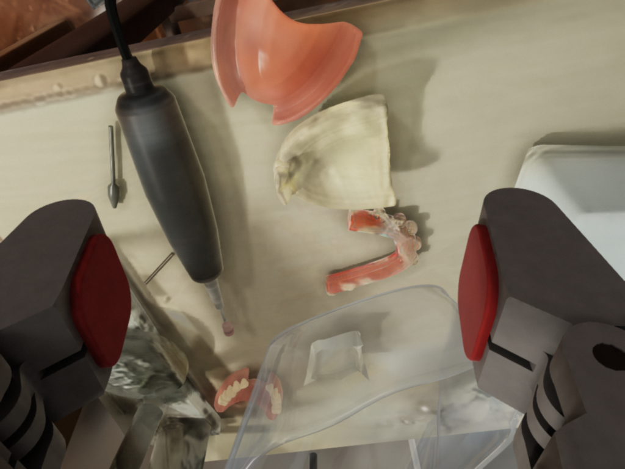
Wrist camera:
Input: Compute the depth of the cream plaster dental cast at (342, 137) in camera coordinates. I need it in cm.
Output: ~20 centimeters
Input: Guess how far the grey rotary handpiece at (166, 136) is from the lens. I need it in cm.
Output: ~20 centimeters
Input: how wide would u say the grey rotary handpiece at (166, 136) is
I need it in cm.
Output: ~3 centimeters
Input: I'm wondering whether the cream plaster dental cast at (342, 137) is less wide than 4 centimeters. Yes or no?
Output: No
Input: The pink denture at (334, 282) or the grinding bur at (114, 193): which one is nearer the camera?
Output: The grinding bur
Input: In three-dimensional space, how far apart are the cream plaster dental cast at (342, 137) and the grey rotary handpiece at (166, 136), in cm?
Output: ~8 centimeters
